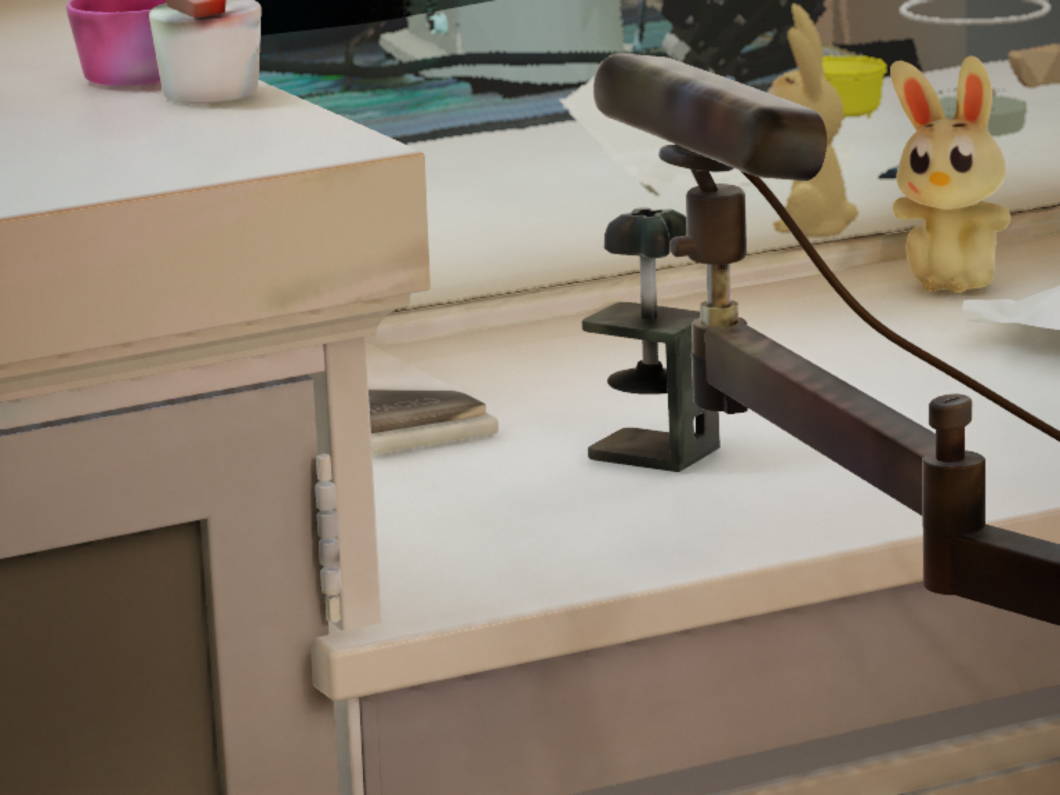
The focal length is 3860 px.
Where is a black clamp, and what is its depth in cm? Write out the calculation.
Location: (632, 232)
Endpoints: (641, 207), (655, 469)
Apparent size = √((655 - 641)² + (469 - 207)²) = 262 px
Physical size ≈ 13.0 cm
Depth = focal length × physical size / apparent size = 3860 × 13.0 / 262 = 191.5 cm
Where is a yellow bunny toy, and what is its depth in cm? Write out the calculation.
Location: (951, 193)
Endpoints: (896, 179), (1006, 170)
Apparent size = √((1006 - 896)² + (179 - 170)²) = 110 px
Physical size ≈ 6.3 cm
Depth = focal length × physical size / apparent size = 3860 × 6.3 / 110 = 221.1 cm
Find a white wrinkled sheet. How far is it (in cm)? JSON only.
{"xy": [1048, 308], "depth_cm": 209.1}
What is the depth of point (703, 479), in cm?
190.4
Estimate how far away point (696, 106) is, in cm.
165.4
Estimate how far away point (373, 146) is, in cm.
165.6
